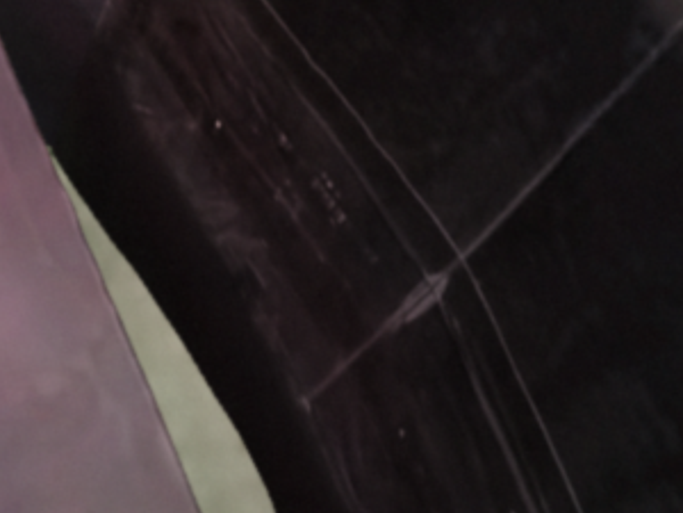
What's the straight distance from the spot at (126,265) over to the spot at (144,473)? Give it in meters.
approximately 1.03 m
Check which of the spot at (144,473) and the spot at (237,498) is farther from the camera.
the spot at (237,498)
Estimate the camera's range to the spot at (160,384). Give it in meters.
approximately 2.12 m
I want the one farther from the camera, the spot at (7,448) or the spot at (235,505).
the spot at (235,505)
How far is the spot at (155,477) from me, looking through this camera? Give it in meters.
approximately 1.24 m
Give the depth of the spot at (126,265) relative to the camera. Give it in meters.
approximately 2.22 m
